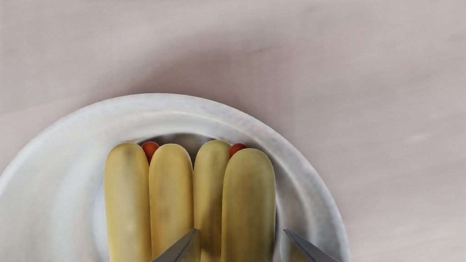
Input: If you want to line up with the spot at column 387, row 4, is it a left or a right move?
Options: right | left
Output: right
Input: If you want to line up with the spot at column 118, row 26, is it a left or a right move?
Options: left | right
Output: left
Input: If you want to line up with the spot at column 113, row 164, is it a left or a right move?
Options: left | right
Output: left
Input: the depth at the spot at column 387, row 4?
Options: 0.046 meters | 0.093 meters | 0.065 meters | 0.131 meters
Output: 0.131 meters
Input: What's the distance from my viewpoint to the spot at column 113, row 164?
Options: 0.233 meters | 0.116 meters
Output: 0.116 meters
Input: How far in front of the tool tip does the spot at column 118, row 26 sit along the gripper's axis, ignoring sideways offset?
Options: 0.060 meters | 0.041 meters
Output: 0.060 meters
